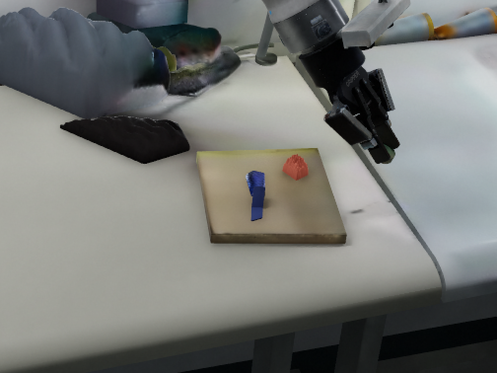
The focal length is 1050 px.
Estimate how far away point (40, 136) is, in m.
1.567
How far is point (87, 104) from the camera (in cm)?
159.6
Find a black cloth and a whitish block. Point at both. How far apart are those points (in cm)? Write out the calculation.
Black cloth: pixel (154, 143), depth ≈ 152.4 cm
Whitish block: pixel (140, 12), depth ≈ 165.6 cm
Difference across the image ≈ 20.8 cm
Depth difference = 165.6 - 152.4 = 13.2 cm
Distance = √(difference across the image² + depth difference²) = √(20.8² + 13.2²) = 24.6 cm
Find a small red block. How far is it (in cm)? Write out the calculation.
Pixel: (300, 170)
Edge pixels: (287, 160), (307, 174)
Apparent span = √((307 - 287)² + (174 - 160)²) = 24 px
Physical span ≈ 3.5 cm
Distance from the camera = focal length · physical span / apparent span = 1050 · 3.5 / 24 = 153.1 cm
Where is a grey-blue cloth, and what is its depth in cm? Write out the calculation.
Pixel: (121, 78)
Edge pixels: (50, 104), (80, 13)
Apparent span = √((80 - 50)² + (104 - 13)²) = 96 px
Physical span ≈ 14.9 cm
Distance from the camera = focal length · physical span / apparent span = 1050 · 14.9 / 96 = 163.0 cm
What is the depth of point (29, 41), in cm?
162.7
